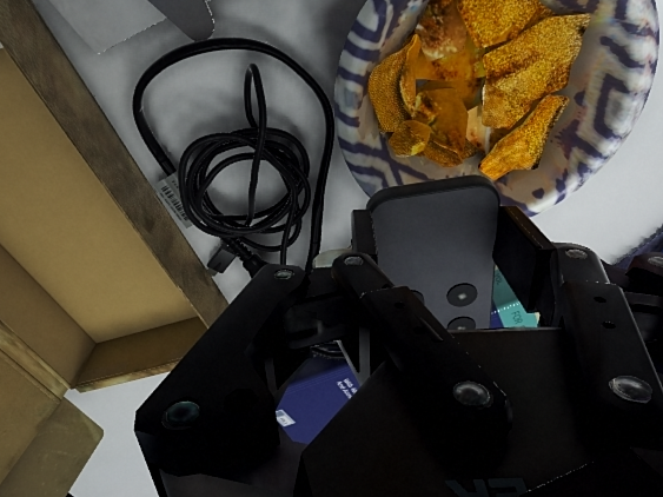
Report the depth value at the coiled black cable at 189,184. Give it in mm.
~256 millimeters.

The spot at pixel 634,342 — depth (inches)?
~3.3 inches.

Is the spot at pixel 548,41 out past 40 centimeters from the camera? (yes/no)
No.

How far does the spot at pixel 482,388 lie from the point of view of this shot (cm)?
~7.3 centimeters.

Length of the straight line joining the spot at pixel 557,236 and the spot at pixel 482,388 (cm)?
~28.0 centimeters.

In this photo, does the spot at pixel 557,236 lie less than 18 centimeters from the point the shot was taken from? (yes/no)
No.

